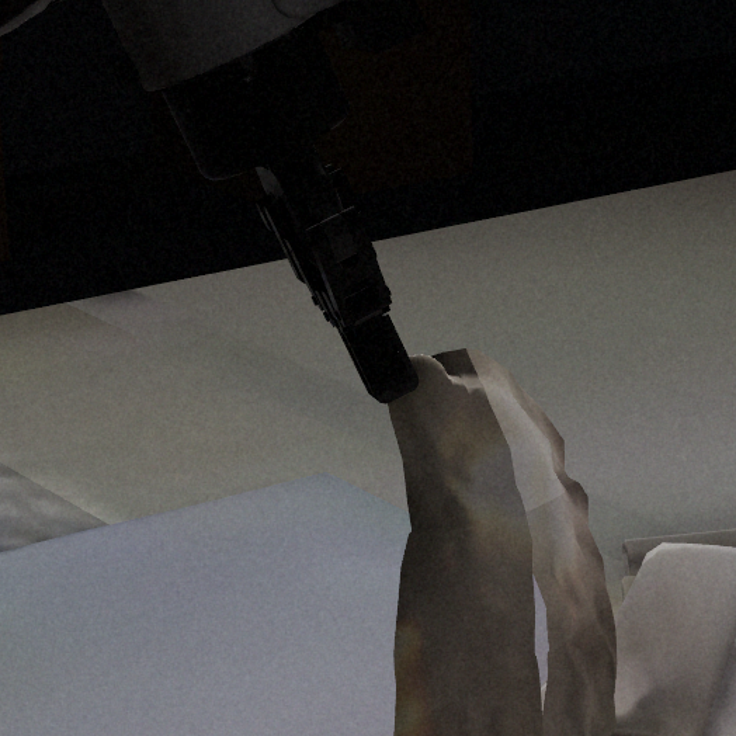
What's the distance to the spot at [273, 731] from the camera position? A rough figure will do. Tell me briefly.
The depth is 2.3 m.
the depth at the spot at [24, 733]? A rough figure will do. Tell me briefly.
It's roughly 2.3 m from the lens.
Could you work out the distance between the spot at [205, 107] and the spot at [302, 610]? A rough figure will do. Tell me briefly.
Straight line: 1.2 m.
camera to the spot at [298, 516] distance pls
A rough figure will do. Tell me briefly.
Maybe 2.7 m.
